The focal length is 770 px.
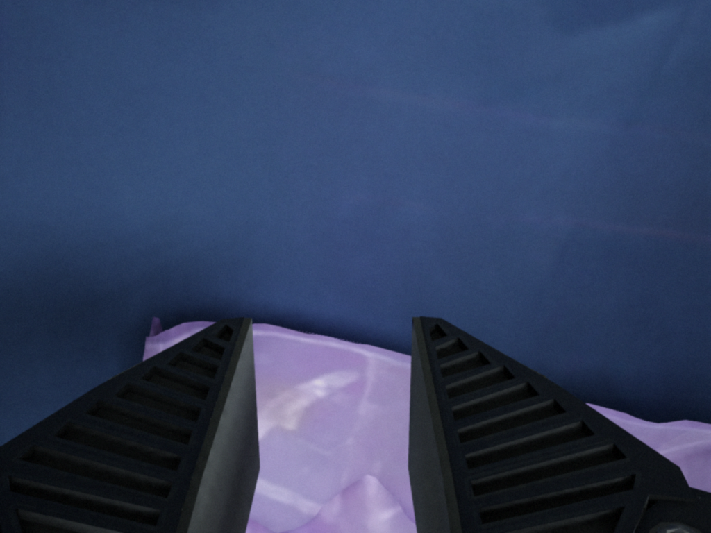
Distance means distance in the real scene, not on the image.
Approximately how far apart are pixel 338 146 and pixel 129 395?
102mm

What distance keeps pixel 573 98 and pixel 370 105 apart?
5.1 centimetres

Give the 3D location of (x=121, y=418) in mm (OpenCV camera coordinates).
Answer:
(-28, 18, 93)

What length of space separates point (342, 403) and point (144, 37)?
0.329 ft

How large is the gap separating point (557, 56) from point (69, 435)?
5.71 inches

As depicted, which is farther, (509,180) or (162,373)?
(509,180)

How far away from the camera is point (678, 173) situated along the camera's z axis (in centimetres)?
20.2

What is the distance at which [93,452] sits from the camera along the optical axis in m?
0.085

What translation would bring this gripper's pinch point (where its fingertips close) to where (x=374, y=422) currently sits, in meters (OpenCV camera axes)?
(0.009, 0.021, 0.085)

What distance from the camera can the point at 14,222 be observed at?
0.181m

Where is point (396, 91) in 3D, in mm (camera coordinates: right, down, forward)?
(10, -42, 183)

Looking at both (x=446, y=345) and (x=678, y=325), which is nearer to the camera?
(x=446, y=345)

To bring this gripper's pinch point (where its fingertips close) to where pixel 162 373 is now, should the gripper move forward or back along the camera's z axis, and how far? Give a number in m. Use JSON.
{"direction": "back", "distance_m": 0.018}

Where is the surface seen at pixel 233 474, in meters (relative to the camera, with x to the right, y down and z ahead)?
(-0.016, 0.027, 0.100)

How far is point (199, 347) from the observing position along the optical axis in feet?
0.355

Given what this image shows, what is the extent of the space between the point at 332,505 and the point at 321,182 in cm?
9.2

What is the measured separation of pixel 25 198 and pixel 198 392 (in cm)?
10.5

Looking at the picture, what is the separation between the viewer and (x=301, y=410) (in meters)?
0.202

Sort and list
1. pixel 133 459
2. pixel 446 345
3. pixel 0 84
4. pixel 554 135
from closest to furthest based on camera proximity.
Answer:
1. pixel 133 459
2. pixel 446 345
3. pixel 0 84
4. pixel 554 135

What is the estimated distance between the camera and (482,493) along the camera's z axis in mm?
80

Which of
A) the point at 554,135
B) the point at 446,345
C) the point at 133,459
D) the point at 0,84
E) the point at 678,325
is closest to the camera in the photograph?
the point at 133,459

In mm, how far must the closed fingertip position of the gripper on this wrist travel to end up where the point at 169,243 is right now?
85

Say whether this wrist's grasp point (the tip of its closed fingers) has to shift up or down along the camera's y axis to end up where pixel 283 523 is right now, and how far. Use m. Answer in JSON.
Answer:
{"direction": "down", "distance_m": 0.053}

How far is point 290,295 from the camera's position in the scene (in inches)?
7.81

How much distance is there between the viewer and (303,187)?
0.189 meters

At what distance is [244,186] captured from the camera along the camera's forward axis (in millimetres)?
186

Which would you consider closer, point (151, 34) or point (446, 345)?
point (446, 345)
